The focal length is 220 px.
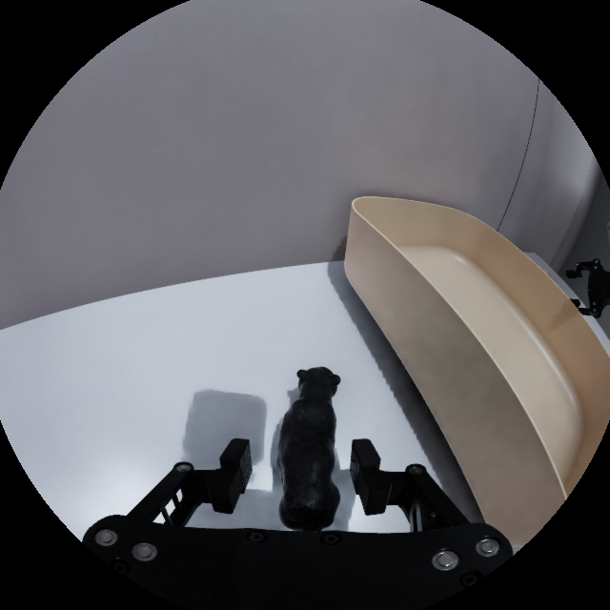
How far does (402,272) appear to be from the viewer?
128 mm

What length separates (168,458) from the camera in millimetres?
97

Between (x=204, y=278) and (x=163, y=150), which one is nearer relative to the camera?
(x=163, y=150)

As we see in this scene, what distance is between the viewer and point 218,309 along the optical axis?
188 millimetres

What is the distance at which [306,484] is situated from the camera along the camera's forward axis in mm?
62

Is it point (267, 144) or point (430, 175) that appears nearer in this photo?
point (267, 144)

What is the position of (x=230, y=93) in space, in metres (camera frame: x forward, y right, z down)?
(0.111, -0.058, -0.162)

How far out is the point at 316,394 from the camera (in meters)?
0.099

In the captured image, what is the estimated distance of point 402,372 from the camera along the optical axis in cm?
15.9

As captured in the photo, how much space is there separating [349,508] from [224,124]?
10.87 inches

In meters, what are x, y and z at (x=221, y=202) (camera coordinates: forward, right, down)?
(0.176, -0.074, -0.091)

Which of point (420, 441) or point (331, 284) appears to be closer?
point (420, 441)

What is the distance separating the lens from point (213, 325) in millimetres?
175

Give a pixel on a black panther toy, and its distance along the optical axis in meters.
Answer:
[315, 469], 0.066 meters

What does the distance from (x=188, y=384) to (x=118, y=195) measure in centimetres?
17.0

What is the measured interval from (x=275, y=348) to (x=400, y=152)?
0.234 m

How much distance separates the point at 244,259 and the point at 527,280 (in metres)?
0.361

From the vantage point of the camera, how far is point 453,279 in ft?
0.842
